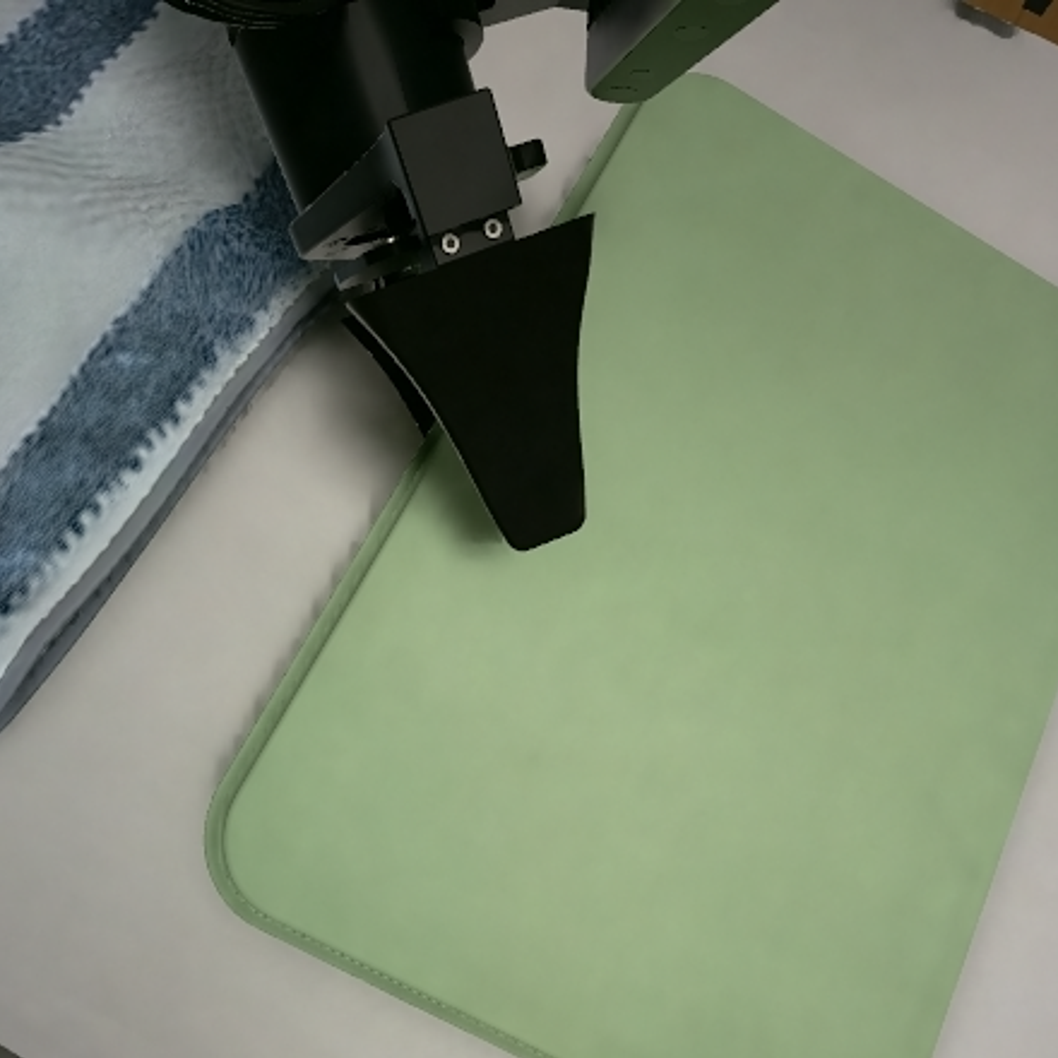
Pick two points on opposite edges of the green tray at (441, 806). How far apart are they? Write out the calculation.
Actual span ≈ 35.7 cm
Edges: (514, 1055), (935, 211)
Span in pixels = √((935 − 514)² + (1055 − 211)²) = 943 px
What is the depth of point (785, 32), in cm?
34.7
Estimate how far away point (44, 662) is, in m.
0.27
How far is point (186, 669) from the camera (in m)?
0.27
